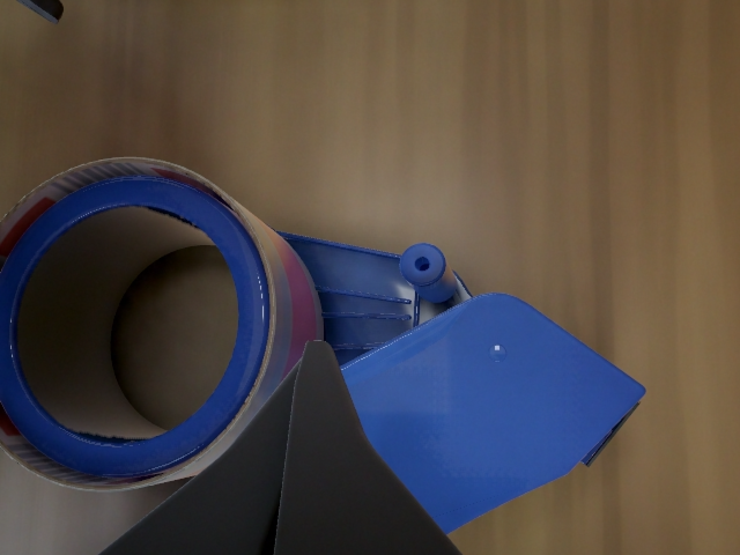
How far ahead of the fingertips is the spot at pixel (391, 53), measured along the gripper's pointing direction? Answer: about 14 centimeters
I need to line up with the spot at pixel (582, 504). How far sideways? Answer: right by 6 centimeters
Can you confirm the jaws are lined up with the spot at pixel (391, 53) to within 4 centimeters? Answer: yes
gripper axis vs the spot at pixel (641, 86): inside 5 centimeters? Answer: no
Teleop check — nudging the hand 2.7 centimeters forward, would it still be short of the spot at pixel (582, 504)? Answer: yes
How far must the jaws travel forward to reach the level of the spot at pixel (641, 86)? Answer: about 12 centimeters
